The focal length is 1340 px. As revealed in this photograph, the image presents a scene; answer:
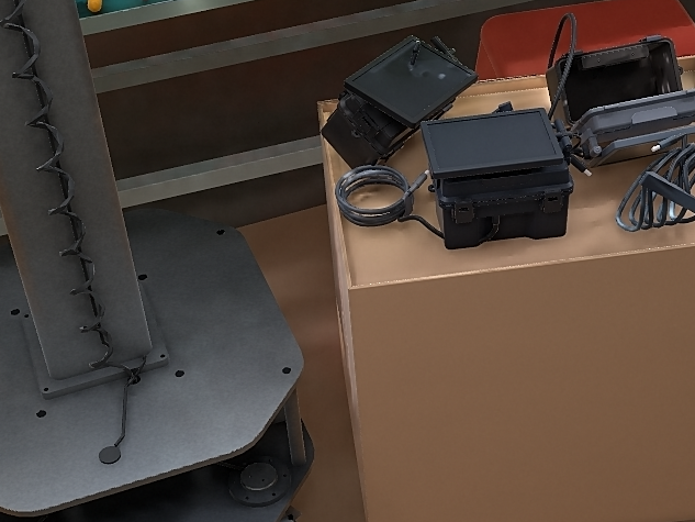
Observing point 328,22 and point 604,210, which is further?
point 328,22

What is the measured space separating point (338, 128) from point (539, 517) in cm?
65.8

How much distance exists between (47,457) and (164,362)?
20.6cm

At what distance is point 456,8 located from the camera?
3019mm

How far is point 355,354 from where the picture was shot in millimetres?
1759

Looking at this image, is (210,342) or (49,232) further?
(210,342)

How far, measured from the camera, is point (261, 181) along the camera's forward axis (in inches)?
110.41

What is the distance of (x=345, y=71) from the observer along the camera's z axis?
3117mm

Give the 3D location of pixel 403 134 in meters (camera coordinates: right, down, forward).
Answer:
(0.076, -0.172, 1.839)

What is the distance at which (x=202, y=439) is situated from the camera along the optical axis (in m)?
1.678

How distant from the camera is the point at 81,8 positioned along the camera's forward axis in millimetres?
1888

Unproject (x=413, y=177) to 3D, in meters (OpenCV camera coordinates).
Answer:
(0.092, -0.117, 1.889)

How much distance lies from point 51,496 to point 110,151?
4.669 feet

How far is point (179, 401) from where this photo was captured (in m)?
1.733

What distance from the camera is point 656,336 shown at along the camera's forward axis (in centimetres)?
179.1

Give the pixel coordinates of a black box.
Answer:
[385, 113]

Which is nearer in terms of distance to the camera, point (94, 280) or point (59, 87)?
point (59, 87)

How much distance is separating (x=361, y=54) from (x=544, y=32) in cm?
92.2
